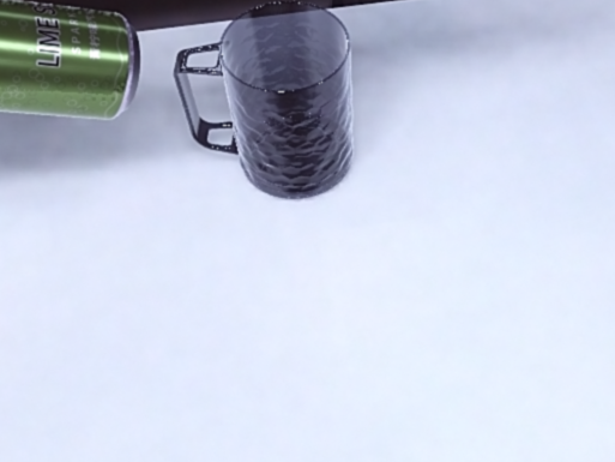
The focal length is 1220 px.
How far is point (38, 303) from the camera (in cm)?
71.2
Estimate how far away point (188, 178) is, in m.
0.774
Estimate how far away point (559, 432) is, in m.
0.668
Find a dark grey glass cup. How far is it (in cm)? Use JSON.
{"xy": [302, 82], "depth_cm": 78.2}
